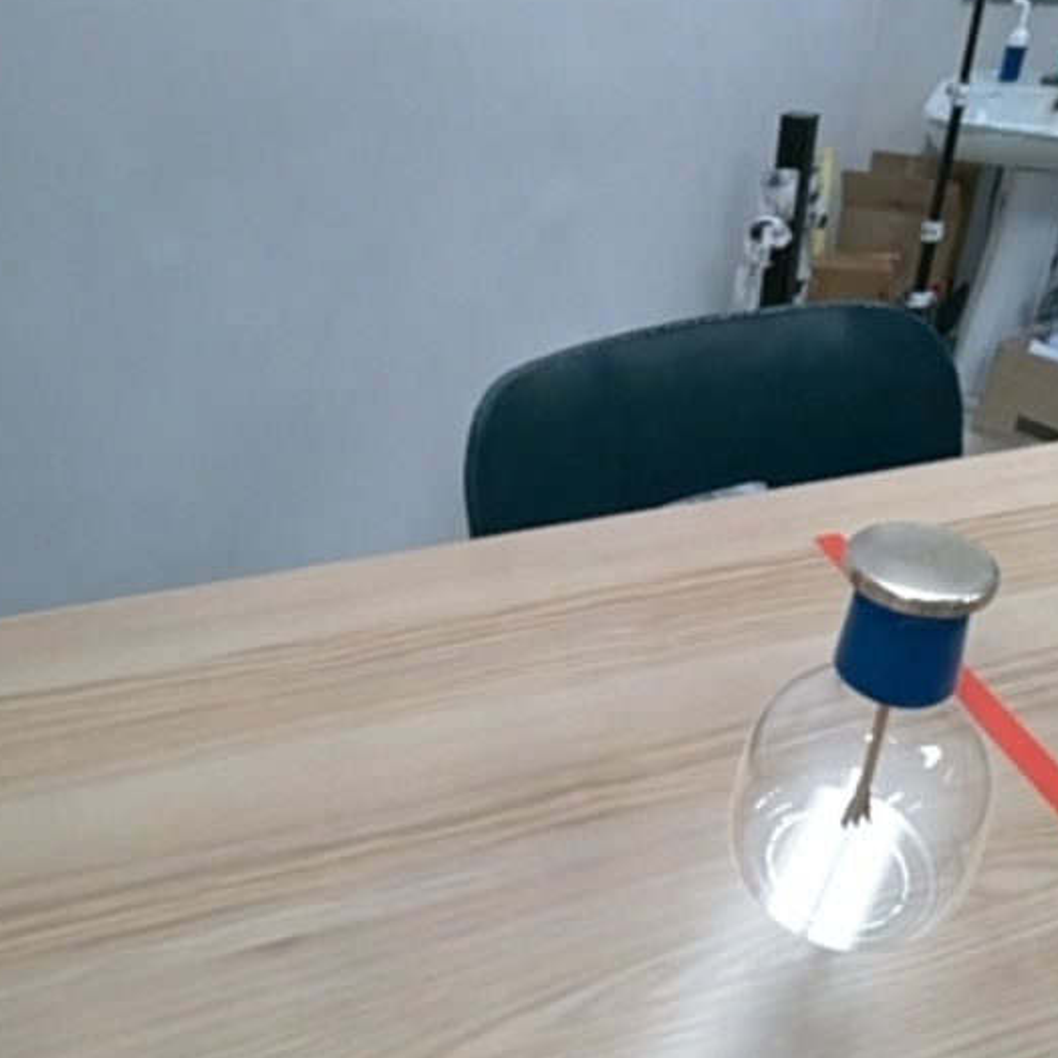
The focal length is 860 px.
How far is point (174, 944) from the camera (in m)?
0.336
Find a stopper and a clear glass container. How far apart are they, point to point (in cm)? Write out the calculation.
Stopper: at (909, 563), depth ≈ 26.8 cm
Clear glass container: at (855, 835), depth ≈ 28.8 cm
Difference across the image ≈ 9.1 cm
Depth difference = 28.8 − 26.8 = 2.0 cm
Straight-line distance = √(difference across the image² + depth difference²) = √(9.1² + 2.0²) = 9.3 cm
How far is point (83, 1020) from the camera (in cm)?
31.2
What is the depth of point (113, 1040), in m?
0.307
